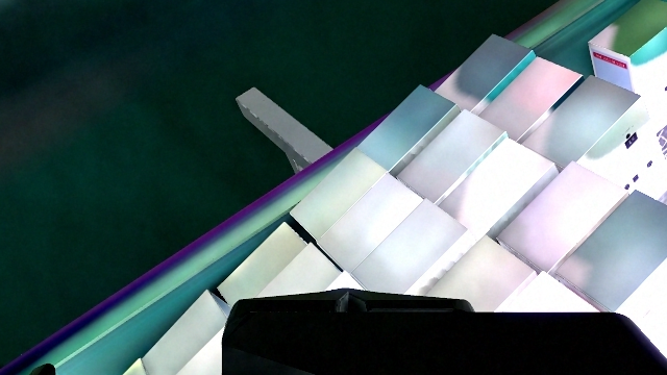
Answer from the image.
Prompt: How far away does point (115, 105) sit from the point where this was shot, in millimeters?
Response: 1137 mm

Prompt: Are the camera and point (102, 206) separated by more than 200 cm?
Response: nope

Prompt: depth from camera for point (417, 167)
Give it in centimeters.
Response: 46.8 cm

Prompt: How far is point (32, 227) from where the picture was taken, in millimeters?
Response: 1156 mm

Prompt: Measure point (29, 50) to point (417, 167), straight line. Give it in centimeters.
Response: 77.1 cm

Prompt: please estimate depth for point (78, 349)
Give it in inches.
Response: 18.1 in

